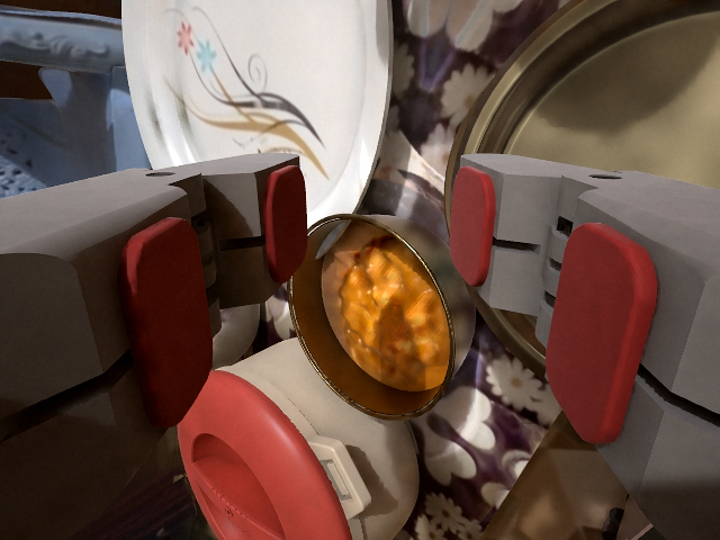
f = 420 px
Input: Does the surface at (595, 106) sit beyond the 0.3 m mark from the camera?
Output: No
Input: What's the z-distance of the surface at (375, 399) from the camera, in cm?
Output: 26.6
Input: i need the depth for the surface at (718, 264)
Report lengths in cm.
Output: 4.3
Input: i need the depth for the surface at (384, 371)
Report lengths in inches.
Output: 10.7
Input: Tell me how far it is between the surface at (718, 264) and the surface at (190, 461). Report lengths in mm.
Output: 367
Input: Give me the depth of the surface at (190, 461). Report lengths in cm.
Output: 33.2
